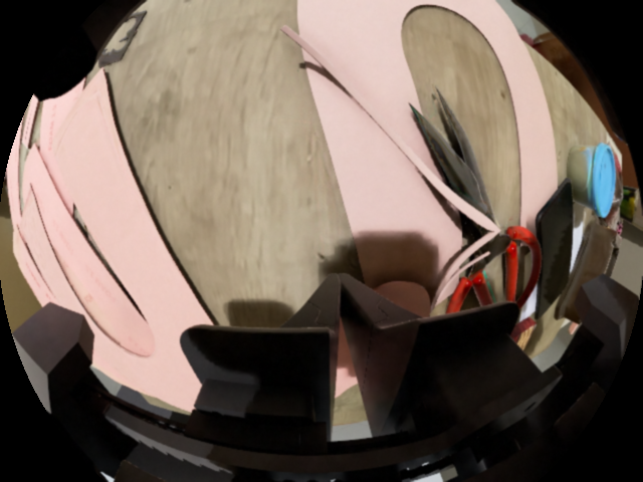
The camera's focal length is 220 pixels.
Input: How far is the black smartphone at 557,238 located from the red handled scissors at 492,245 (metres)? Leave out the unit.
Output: 0.115
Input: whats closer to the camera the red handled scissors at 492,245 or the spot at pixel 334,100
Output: spot at pixel 334,100
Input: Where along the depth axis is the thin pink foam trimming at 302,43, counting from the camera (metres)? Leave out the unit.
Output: 0.071
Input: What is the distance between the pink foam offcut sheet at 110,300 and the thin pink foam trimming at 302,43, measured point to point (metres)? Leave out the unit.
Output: 0.217
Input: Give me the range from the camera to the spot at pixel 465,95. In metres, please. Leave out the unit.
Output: 0.096
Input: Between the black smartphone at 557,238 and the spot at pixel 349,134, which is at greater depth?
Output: black smartphone at 557,238
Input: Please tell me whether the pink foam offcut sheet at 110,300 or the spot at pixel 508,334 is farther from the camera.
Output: pink foam offcut sheet at 110,300
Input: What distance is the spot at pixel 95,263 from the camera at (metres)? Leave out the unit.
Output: 0.106
